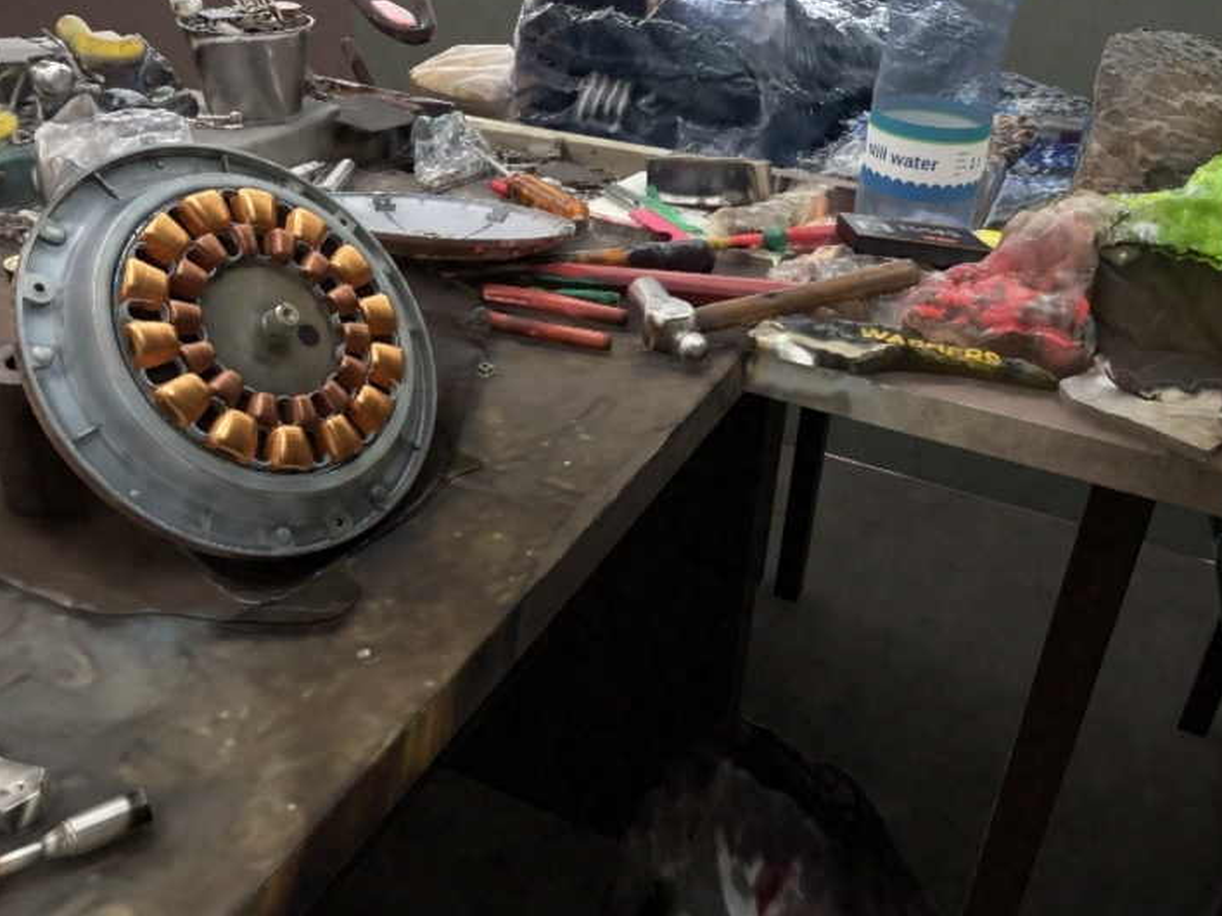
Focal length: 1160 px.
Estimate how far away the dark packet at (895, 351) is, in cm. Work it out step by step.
Actual span ≈ 18.3 cm
Opposite edges: (746, 333), (1049, 371)
Span in pixels = √((1049 - 746)² + (371 - 333)²) = 305 px
Distance = focal length × actual span / span in pixels = 1160 × 18.3 / 305 = 69.6 cm
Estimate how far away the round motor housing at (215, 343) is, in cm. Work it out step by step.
Actual span ≈ 20.7 cm
Opposite edges: (60, 189), (386, 514)
Span in pixels = √((386 - 60)² + (514 - 189)²) = 460 px
Distance = focal length × actual span / span in pixels = 1160 × 20.7 / 460 = 52.2 cm
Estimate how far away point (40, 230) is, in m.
0.49
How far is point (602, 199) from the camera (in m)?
0.94
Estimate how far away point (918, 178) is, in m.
0.86
